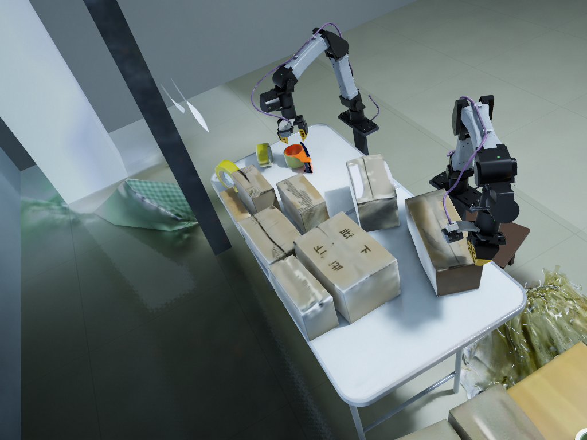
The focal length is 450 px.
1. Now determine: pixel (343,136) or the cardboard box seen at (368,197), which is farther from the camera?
It would be pixel (343,136).
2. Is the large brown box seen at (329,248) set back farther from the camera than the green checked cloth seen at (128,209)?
no
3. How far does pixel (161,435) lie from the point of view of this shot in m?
1.94 m.
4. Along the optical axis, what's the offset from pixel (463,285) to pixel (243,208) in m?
Close to 0.38 m.
